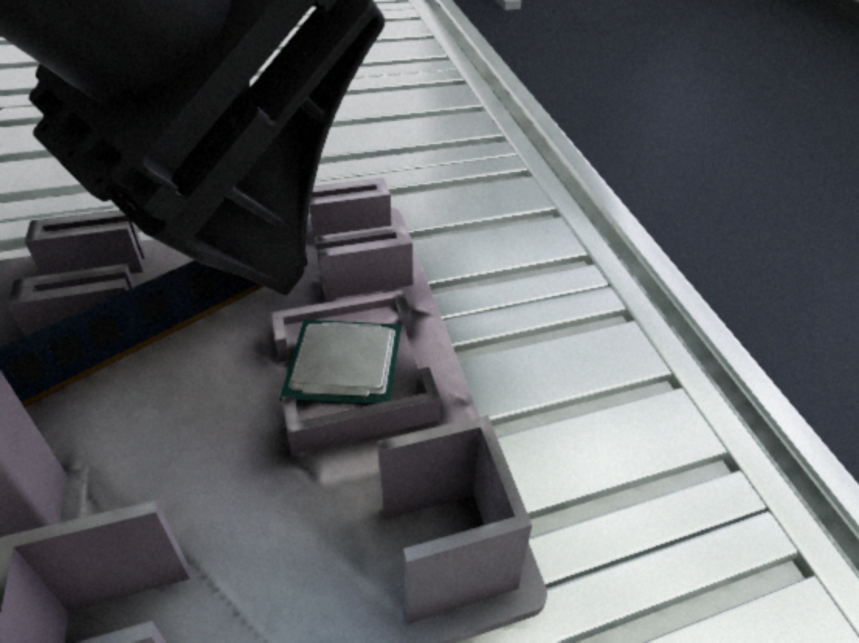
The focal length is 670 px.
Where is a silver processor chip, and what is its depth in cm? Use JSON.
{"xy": [351, 360], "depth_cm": 24.7}
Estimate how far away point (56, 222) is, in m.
0.277
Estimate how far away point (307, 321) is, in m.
0.264
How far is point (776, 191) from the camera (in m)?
1.794
